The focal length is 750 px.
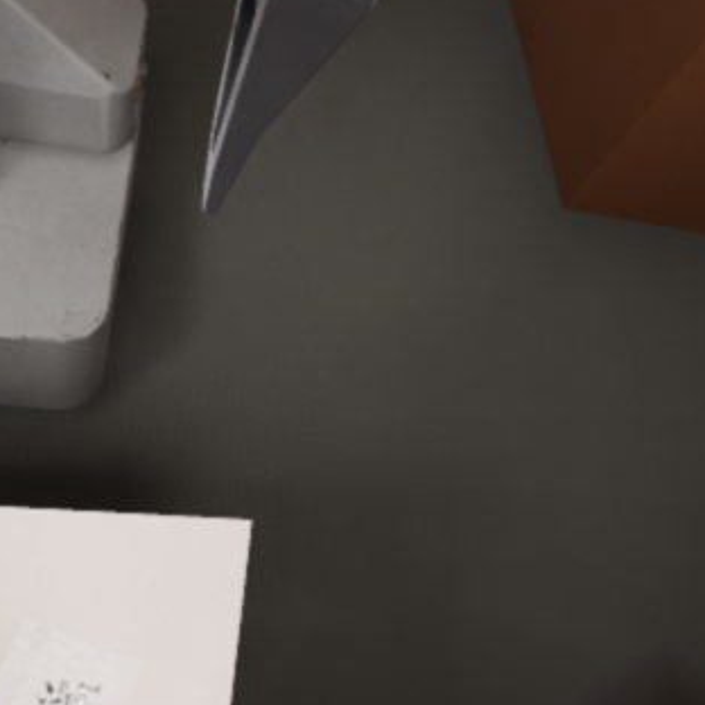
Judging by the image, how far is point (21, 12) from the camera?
779 millimetres

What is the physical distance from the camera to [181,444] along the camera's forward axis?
3.522 ft

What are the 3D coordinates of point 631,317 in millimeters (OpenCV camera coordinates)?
(541, -71, 1462)

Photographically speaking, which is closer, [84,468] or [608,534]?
[84,468]

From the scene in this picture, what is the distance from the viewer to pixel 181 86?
1385 millimetres

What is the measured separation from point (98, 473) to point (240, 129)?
93.9cm

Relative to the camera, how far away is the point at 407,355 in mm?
1260

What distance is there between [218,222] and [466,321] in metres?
0.470

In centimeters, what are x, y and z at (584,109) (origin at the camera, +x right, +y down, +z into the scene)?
(47.6, -49.9, 149.5)

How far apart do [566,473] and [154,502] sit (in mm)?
650

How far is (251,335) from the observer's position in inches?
46.71

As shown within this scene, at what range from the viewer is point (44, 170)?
90.6 centimetres

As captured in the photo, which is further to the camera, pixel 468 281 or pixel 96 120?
pixel 468 281

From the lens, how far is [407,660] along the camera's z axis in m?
1.040

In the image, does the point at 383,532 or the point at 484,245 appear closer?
the point at 383,532

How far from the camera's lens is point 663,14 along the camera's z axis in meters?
1.277

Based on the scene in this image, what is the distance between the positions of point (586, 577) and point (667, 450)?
303mm

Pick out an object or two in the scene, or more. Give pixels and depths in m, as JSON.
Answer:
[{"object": "white rectangular card", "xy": [107, 669], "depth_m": 0.270}]
